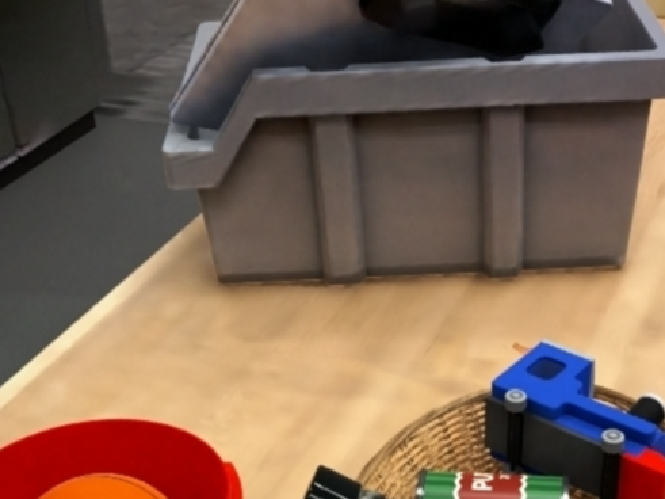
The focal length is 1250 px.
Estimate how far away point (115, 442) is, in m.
0.659
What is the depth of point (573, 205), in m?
0.902
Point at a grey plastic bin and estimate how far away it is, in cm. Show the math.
Pixel: (417, 179)
Endpoints: (203, 219), (648, 120)
Apparent size = sqrt((648 - 203)**2 + (219 - 120)**2) = 456 px
Physical size ~ 32.1 cm
Depth = focal length * physical size / apparent size = 1250 * 32.1 / 456 = 88.0 cm
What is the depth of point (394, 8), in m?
0.809
